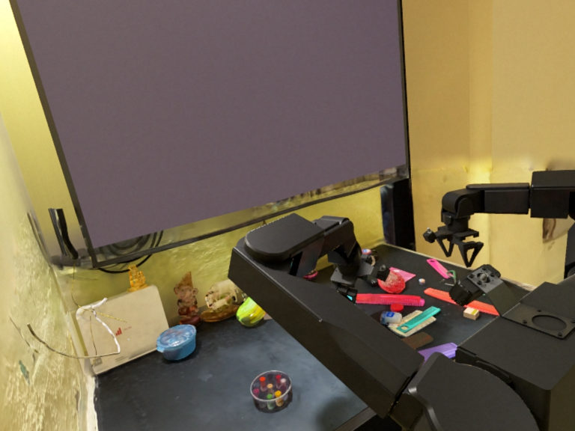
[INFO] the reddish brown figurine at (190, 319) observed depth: 1038 mm
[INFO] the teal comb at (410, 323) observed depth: 888 mm
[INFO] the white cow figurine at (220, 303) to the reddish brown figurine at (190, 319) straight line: 99 mm
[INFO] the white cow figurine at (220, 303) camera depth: 1044 mm
